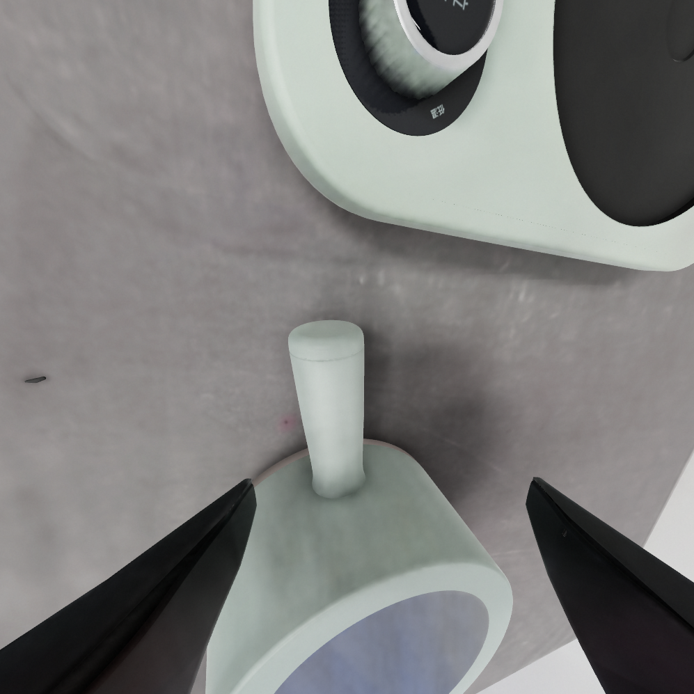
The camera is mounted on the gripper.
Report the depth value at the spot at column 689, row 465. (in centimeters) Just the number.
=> 38.4
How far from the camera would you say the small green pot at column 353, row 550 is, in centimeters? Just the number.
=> 12.7
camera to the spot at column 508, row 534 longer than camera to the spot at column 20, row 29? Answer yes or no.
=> Yes.
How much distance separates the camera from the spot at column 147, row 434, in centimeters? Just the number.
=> 16.7
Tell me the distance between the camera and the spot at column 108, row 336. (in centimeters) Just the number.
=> 15.1
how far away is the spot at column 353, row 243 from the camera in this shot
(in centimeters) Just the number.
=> 16.9
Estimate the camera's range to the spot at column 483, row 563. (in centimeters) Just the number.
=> 13.4
